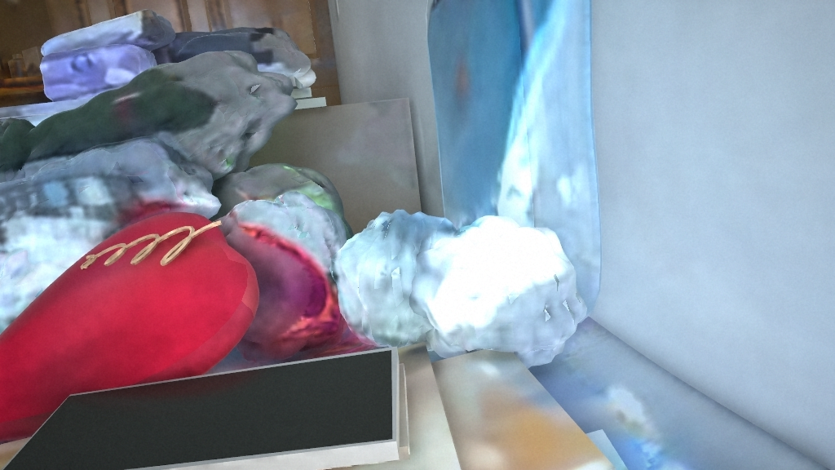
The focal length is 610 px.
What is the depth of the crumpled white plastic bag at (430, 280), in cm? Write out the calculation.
Physical span: about 16.1 cm
Endpoints: (329, 268), (583, 300)
Span in pixels = sqrt((583 - 329)^2 + (300 - 268)^2) = 256 px
Distance = focal length * physical span / span in pixels = 610 * 16.1 / 256 = 38.4 cm
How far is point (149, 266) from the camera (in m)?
0.321
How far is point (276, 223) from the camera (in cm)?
38.8
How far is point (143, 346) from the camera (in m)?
0.286
